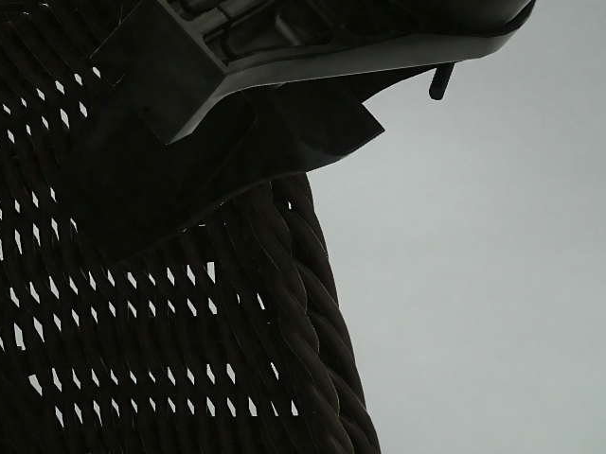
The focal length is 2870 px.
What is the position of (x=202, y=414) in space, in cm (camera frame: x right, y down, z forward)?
(-2.1, 4.0, 60.8)

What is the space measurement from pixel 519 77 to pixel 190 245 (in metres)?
0.28

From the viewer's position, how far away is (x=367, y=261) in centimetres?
77.3

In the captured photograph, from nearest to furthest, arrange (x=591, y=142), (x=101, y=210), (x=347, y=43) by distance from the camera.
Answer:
(x=347, y=43) < (x=101, y=210) < (x=591, y=142)

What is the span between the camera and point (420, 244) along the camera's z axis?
0.78m

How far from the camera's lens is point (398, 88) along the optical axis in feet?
2.79

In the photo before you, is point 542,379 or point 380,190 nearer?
point 542,379

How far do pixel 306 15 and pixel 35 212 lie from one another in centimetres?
13.7

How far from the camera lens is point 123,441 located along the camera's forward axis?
2.056 ft

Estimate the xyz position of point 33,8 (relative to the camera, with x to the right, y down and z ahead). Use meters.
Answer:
(-0.055, -0.044, 0.581)

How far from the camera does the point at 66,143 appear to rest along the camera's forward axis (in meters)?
0.60

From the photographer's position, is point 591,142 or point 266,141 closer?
point 266,141

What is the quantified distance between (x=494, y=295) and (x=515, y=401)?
4.8 centimetres

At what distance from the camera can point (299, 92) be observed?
519 mm

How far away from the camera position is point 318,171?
0.81 metres

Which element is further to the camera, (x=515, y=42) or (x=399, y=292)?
(x=515, y=42)

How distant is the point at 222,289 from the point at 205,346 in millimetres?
14

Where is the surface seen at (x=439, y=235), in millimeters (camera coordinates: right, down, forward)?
(37, 2, 784)

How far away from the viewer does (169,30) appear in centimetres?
47.1

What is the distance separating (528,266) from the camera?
0.77 metres

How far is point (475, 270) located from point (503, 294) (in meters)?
0.01

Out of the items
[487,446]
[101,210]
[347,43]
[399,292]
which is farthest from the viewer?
[399,292]
